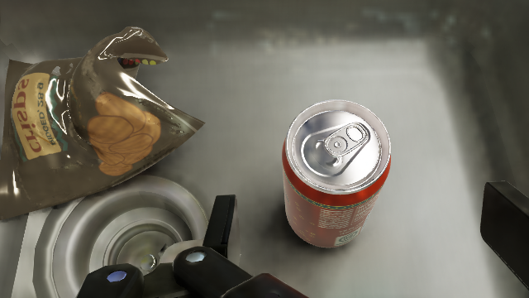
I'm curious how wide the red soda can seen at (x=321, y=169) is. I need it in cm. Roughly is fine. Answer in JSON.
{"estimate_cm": 5}
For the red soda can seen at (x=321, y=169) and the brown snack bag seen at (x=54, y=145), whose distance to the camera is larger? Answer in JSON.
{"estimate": "brown snack bag"}
